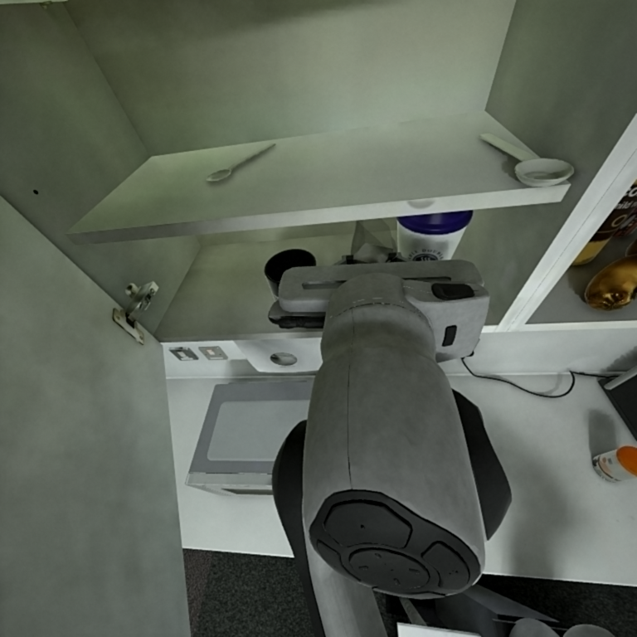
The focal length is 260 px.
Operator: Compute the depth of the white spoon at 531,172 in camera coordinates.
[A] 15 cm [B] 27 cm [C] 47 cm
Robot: B
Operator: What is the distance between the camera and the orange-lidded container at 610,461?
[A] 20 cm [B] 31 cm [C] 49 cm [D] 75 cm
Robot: D
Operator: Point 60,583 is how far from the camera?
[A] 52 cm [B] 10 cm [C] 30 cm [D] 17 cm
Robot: D
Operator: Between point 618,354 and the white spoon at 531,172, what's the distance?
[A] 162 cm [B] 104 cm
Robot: B
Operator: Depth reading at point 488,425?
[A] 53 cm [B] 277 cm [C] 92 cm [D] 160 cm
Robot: C
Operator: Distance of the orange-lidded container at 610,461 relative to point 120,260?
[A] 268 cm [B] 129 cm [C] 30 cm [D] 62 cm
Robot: B
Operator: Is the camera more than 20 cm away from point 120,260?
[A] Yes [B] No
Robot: A
